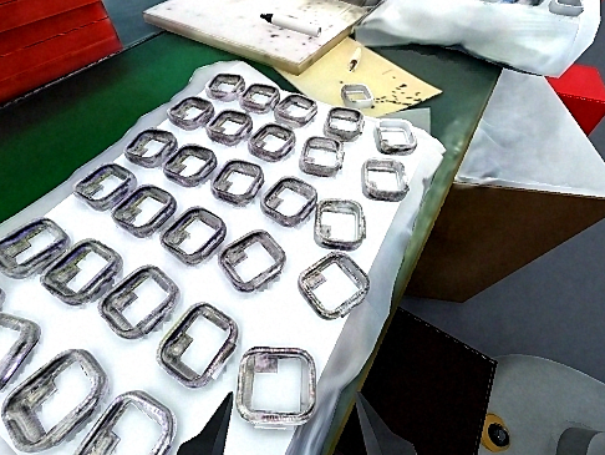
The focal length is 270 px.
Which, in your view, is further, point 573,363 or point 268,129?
point 573,363

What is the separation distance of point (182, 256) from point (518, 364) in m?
0.858

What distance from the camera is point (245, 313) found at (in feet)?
0.645

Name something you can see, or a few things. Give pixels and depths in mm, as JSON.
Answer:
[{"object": "white board", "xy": [225, 29], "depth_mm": 512}]

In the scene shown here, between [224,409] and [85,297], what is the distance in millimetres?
151

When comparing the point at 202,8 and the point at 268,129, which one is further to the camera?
the point at 202,8

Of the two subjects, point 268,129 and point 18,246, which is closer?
point 18,246

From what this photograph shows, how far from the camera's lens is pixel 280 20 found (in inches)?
19.99

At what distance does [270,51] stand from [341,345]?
48.2 cm

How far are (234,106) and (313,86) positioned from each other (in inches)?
6.39

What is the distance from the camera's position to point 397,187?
0.907ft

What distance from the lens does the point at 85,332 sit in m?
0.181

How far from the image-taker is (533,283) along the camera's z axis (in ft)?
3.616

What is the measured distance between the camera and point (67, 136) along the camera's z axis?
13.99 inches

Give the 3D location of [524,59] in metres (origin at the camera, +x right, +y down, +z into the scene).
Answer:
(0.343, -0.262, 0.452)

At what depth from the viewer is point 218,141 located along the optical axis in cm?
30.0

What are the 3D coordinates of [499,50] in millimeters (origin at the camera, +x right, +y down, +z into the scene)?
(319, -289, 472)

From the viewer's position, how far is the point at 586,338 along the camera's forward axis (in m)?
0.991
